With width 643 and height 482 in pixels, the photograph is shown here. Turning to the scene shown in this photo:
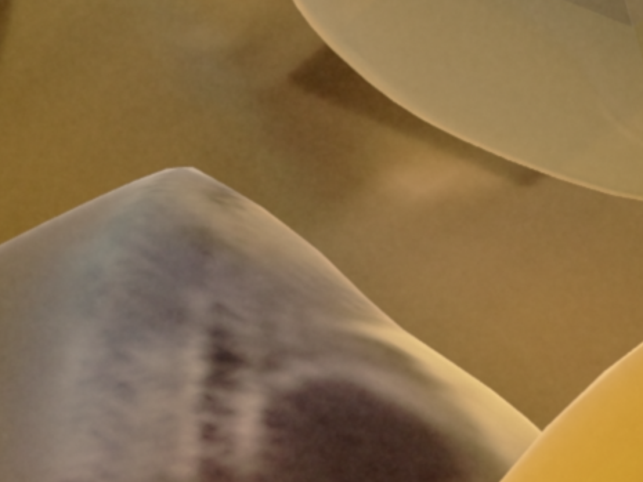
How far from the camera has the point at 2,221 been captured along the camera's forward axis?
63.8 centimetres

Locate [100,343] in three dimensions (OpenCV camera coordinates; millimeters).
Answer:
(-21, 10, 546)

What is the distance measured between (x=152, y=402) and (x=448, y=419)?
1.10 inches

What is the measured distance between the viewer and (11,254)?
1.882ft

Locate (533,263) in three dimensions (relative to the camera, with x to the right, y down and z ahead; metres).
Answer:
(0.022, 0.002, 0.601)

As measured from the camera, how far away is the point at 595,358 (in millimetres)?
584

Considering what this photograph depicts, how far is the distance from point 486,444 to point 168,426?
1.16 inches

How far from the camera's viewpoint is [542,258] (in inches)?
23.68

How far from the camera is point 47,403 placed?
53.9 cm

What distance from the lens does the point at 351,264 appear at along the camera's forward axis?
0.611 meters

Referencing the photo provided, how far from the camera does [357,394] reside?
0.531 m

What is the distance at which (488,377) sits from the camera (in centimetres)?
58.6

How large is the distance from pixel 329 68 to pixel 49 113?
0.033 metres

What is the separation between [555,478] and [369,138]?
17.0 cm

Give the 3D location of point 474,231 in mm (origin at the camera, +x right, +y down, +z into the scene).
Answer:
(16, -1, 610)

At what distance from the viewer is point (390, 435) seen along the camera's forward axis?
0.525 meters

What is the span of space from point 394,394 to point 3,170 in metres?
0.126
